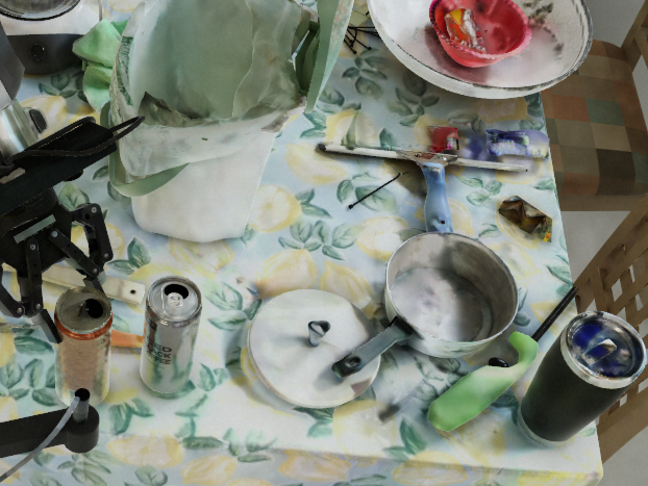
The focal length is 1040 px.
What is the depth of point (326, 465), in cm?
115.5
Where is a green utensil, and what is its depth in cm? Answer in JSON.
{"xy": [476, 384], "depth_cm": 118.8}
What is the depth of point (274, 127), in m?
1.083
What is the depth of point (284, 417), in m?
1.154
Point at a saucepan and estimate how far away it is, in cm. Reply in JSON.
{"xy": [454, 276], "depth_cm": 129.3}
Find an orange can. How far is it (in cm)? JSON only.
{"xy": [91, 350], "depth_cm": 102.1}
